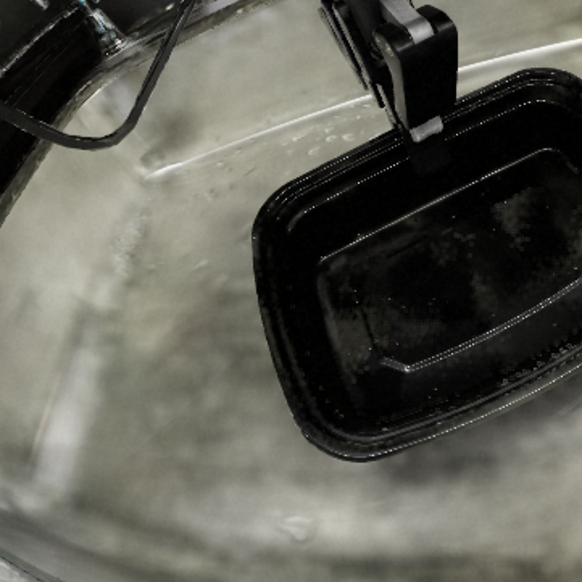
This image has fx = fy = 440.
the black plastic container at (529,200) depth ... 9.1 inches.
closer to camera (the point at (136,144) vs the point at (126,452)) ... The point at (126,452).
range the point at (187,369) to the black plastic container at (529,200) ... 9.8 inches.
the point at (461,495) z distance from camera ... 7.6 inches.
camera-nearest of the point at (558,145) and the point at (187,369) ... The point at (558,145).
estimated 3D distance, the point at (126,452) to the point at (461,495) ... 8.6 inches.
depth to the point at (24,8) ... 12.3 inches.
